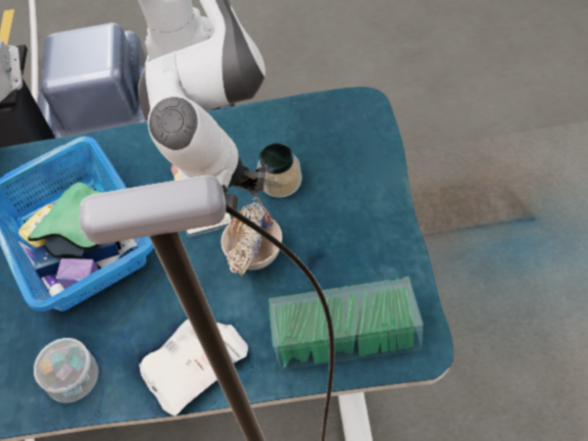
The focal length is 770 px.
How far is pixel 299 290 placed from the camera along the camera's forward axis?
1457 millimetres

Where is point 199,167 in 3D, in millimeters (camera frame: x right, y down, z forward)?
(-135, -75, 1091)

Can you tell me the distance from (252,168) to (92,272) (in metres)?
0.408

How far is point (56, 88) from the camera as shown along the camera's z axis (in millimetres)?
1828

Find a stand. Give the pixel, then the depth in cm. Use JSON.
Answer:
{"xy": [106, 212], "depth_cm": 45.9}

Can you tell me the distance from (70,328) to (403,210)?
691 mm

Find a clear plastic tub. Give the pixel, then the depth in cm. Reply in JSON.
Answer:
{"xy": [82, 389], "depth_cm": 135.7}

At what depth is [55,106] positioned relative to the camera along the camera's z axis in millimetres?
1871

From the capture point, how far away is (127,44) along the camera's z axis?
1.949 metres

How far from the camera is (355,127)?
1673 mm

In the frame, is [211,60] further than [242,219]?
Yes

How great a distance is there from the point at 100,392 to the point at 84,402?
3.4 cm

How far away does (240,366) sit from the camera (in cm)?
138.0

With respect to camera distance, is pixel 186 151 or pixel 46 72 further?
pixel 46 72

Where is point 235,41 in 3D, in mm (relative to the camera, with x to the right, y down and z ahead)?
(-82, -249, 1065)

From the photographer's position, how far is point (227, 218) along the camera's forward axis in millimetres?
1566

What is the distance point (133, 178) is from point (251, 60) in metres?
0.670

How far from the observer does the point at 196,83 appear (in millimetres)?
1073

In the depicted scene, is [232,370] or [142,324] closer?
[232,370]
